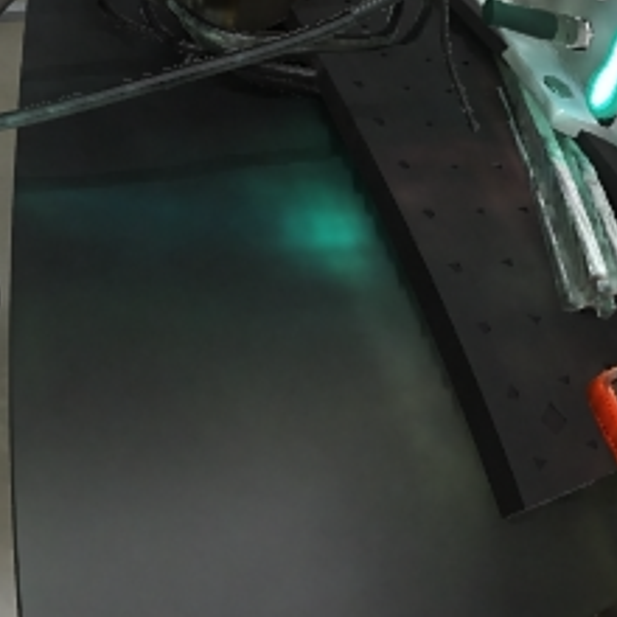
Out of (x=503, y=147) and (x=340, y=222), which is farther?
(x=503, y=147)

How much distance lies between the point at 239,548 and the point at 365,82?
204 millimetres

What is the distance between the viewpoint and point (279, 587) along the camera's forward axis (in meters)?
0.160

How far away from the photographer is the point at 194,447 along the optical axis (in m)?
0.177

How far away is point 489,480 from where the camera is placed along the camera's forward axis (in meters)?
0.193

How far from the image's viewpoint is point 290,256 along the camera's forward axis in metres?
0.229

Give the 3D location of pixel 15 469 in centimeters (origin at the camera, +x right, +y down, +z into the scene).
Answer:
(-7.8, 4.9, 15.6)

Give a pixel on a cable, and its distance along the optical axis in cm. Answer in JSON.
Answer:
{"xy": [200, 65], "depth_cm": 20.1}

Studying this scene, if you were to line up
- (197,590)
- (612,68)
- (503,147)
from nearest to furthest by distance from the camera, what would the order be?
(197,590) < (612,68) < (503,147)

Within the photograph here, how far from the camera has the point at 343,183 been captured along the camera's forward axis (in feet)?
0.852

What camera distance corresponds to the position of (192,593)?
0.502ft

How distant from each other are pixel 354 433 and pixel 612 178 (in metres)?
0.157

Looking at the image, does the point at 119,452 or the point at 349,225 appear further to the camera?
the point at 349,225

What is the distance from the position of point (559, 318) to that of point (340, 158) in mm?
118

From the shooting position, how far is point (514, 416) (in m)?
0.194

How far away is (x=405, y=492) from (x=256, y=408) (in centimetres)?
5.4

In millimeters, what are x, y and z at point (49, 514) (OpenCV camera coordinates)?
(-66, 60, 153)

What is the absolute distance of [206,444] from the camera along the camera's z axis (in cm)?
17.9
